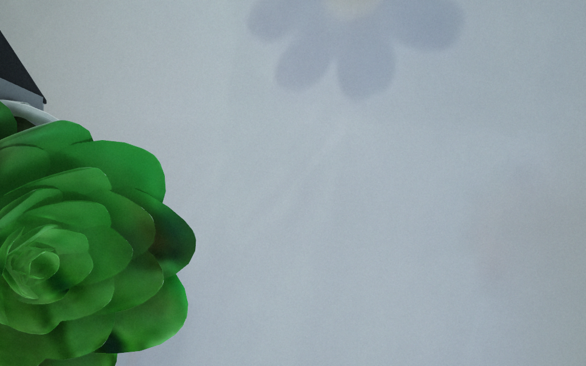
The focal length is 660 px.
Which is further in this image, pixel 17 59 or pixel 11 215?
pixel 17 59

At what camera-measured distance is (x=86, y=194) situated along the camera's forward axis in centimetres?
12.1

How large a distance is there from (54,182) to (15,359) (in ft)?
0.11

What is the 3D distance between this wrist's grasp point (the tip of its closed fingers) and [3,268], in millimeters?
53

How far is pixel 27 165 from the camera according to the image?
0.382 ft

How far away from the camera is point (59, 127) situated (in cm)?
11.1

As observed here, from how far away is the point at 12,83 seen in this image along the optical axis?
5.65 inches

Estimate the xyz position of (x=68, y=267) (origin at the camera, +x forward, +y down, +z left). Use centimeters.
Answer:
(12.4, 1.6, 4.2)

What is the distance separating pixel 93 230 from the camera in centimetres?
12.3

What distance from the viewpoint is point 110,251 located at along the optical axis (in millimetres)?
124

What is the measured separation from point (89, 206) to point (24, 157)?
0.01m

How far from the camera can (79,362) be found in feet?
0.43

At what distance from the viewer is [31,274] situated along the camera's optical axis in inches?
4.67

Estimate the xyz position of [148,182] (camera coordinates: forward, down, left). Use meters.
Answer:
(0.125, 0.000, 0.027)

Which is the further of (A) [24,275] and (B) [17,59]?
(B) [17,59]

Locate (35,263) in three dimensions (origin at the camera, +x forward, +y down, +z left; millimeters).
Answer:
(124, 15, 48)

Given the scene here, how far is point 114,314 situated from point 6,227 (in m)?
0.03

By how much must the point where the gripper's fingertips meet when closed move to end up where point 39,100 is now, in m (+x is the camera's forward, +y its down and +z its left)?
(-0.005, -0.034, -0.014)

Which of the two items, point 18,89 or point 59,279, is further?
point 18,89

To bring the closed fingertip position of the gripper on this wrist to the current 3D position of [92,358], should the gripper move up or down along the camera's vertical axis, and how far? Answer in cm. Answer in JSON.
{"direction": "down", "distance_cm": 2.1}

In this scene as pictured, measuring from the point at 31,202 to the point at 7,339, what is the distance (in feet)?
0.09

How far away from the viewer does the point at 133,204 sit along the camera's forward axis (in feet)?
0.39

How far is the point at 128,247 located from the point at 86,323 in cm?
1.9
